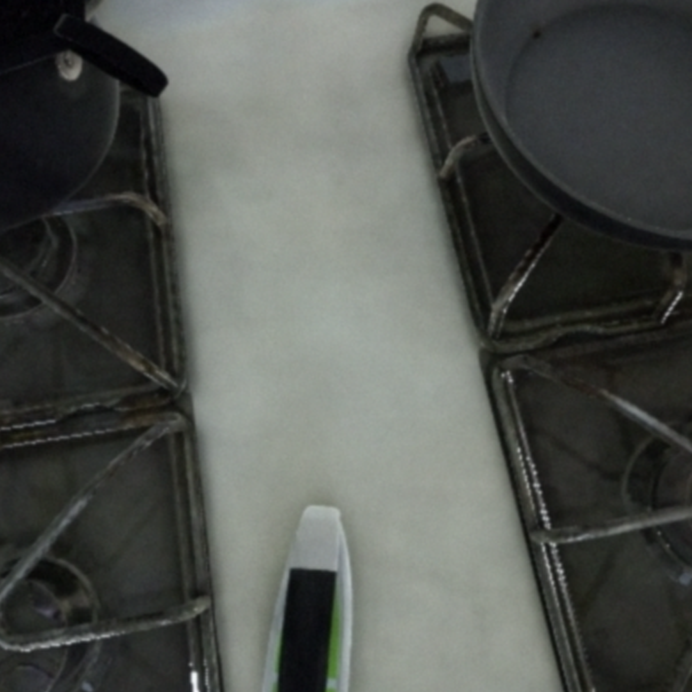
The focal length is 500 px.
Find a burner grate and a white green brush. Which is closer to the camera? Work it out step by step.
Burner grate: at (176, 385), depth ≈ 28.2 cm
White green brush: at (311, 660), depth ≈ 19.9 cm
Compare the depths: 19.9 < 28.2
Closer to the camera: white green brush
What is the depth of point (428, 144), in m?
0.32
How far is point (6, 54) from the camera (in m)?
0.18
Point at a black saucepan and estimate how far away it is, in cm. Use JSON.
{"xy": [23, 114], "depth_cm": 21.3}
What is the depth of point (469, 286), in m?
0.30
